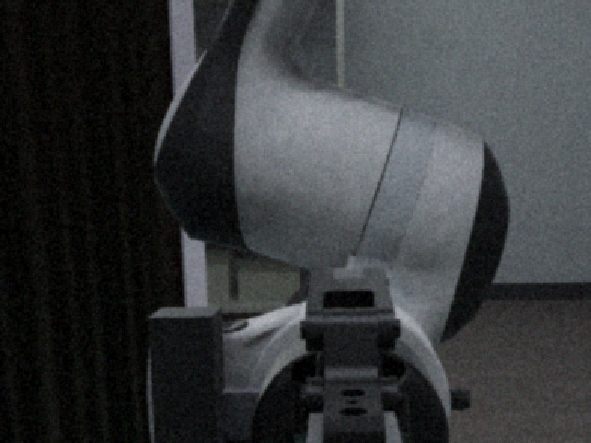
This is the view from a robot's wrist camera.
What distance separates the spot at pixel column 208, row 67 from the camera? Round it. about 39 centimeters
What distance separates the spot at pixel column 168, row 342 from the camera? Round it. about 32 centimeters
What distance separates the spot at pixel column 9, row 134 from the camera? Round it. about 90 centimeters
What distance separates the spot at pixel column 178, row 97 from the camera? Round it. about 41 centimeters
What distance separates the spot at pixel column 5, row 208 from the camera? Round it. about 91 centimeters
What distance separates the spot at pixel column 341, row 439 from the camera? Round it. about 18 centimeters
